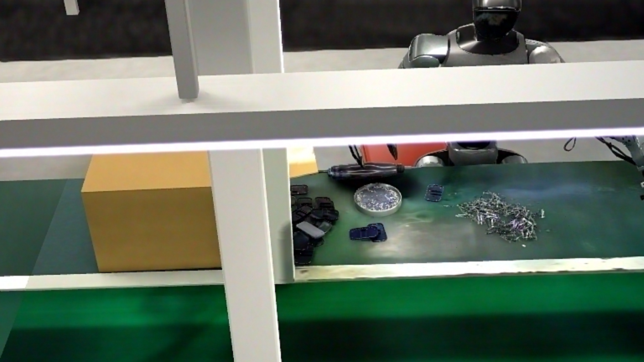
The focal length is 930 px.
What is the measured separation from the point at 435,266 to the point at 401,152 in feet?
3.096

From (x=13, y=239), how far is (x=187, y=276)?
1.559 feet

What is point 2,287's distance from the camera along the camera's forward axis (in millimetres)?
2144

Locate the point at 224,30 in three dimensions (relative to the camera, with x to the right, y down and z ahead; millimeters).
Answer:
(-133, -206, 1276)

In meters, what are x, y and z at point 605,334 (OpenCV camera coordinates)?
(0.595, 0.323, 1.958)

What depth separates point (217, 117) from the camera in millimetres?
963

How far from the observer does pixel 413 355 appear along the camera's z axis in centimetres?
193.0

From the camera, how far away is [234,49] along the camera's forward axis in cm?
129.3

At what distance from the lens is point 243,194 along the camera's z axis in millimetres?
1437

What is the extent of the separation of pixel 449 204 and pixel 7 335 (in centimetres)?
108.7

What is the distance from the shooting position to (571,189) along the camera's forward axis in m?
2.375

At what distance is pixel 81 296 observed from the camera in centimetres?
211.9

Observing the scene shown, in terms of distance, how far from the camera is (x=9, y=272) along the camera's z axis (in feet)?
7.188

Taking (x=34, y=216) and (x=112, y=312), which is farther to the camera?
(x=34, y=216)

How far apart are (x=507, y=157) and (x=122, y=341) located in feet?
3.869

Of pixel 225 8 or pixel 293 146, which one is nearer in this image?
pixel 225 8

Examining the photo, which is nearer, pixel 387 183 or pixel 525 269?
pixel 525 269
